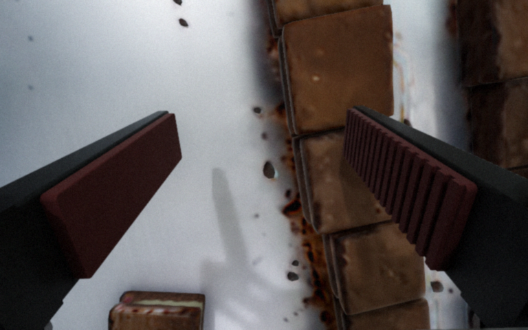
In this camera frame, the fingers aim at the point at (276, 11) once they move up.
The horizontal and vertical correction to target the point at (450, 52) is 12.5 cm to the right and 3.3 cm up.
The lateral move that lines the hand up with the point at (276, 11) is 0.8 cm to the right.
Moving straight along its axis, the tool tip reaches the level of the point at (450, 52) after 6.6 cm.
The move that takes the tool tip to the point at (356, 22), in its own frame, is 4.9 cm to the right, 4.7 cm up and 3.2 cm forward.
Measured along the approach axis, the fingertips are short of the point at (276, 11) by 3.9 cm.
